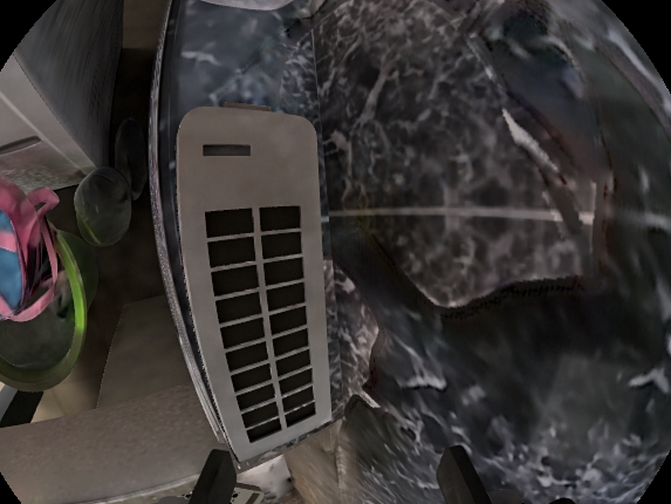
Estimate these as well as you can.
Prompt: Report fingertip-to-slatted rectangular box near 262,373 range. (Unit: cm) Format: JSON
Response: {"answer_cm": 9.2}

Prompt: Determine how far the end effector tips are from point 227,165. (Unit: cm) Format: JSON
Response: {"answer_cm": 15.9}

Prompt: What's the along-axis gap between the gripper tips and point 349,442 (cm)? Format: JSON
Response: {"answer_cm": 14.5}

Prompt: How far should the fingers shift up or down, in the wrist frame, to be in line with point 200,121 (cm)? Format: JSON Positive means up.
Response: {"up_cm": 15.9}

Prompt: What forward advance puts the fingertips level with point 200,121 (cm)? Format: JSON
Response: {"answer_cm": 5.0}

